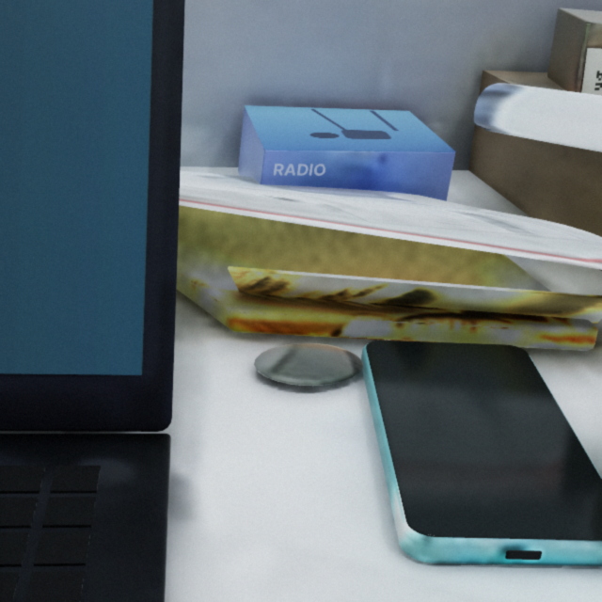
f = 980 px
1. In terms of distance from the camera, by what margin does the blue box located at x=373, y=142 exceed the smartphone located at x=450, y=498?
Around 31.0 centimeters
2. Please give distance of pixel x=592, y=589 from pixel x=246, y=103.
Around 50.2 centimeters
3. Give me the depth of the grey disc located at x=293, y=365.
Around 42.3 centimeters
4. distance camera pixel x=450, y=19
Around 74.3 centimeters
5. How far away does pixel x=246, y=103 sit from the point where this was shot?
Around 73.4 centimeters
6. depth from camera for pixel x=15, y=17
Around 34.4 centimeters
